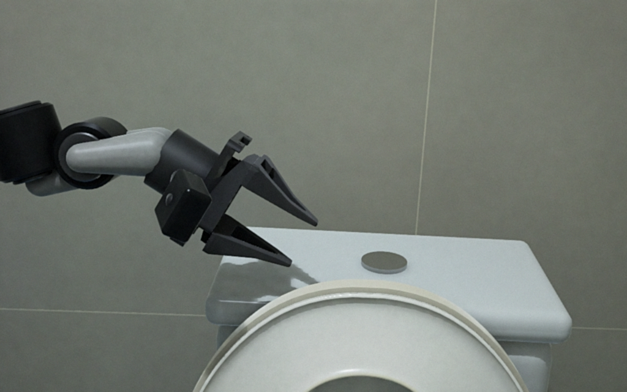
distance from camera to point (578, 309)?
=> Its depth is about 40.2 inches.
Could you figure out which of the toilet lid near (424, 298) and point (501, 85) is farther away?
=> Point (501, 85).
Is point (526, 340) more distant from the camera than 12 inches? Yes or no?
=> Yes
